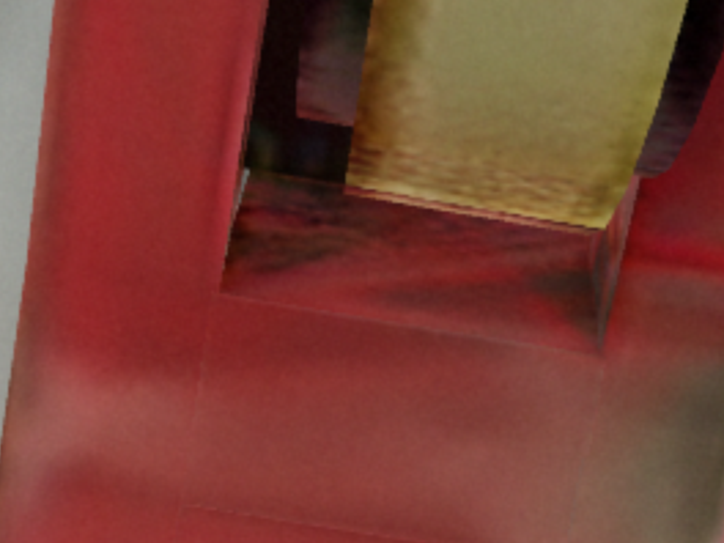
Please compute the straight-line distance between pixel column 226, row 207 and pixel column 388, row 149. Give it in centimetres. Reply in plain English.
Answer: The segment joining pixel column 226, row 207 and pixel column 388, row 149 has a length of 4.0 cm.
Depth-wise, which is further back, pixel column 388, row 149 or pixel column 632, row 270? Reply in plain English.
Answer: Of pixel column 388, row 149 and pixel column 632, row 270, the one with the larger depth is pixel column 632, row 270.
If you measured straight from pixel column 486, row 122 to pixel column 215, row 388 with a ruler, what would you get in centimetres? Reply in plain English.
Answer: As the crow flies, pixel column 486, row 122 to pixel column 215, row 388 is 5.6 cm.
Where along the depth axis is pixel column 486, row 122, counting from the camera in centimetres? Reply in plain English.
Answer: Looking through the camera, pixel column 486, row 122 is about 14.4 cm away.
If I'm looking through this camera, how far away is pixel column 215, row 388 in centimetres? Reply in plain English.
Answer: Relative to the camera, pixel column 215, row 388 sits at a depth of 19.3 cm.
